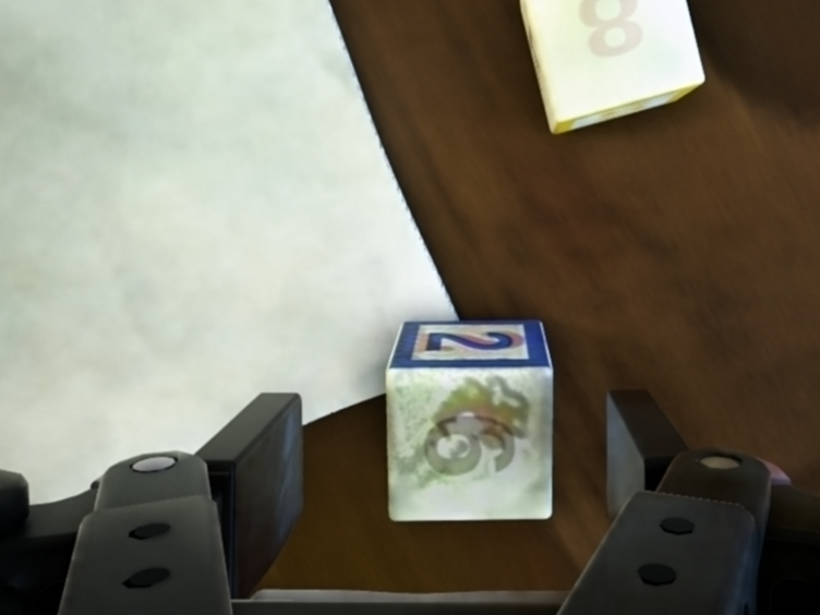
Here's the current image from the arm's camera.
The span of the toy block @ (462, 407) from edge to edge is 3.0 cm.
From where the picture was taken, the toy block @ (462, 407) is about 14.9 cm away.
